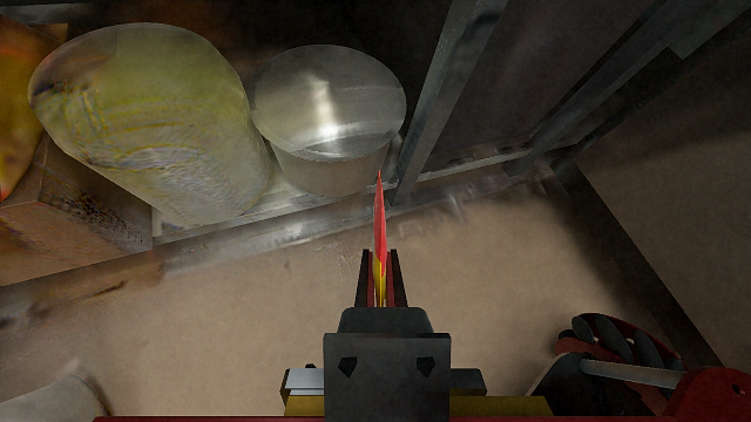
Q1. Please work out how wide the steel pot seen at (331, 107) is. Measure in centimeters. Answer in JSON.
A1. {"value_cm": 24.5}

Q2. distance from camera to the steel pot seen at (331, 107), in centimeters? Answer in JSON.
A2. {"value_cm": 38.6}

